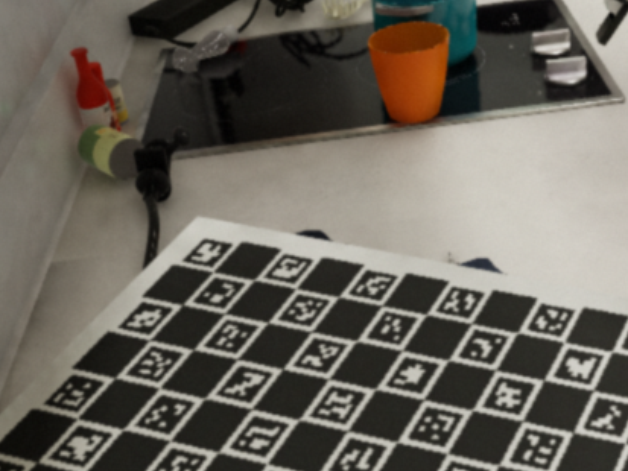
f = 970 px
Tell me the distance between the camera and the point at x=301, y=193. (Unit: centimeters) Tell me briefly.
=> It's about 88.6 centimeters away.
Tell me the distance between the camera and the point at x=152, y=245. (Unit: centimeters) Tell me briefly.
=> It's about 81.7 centimeters away.
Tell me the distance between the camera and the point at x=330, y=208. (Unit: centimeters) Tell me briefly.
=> It's about 85.7 centimeters away.
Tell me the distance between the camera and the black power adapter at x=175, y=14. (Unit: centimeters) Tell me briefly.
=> It's about 126.4 centimeters away.
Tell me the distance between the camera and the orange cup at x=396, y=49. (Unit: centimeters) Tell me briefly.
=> It's about 98.3 centimeters away.
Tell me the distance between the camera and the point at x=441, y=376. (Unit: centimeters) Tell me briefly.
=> It's about 55.0 centimeters away.
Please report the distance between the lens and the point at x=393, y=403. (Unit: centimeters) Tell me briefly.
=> 53.6 centimeters or so.
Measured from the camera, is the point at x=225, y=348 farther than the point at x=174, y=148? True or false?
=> False.
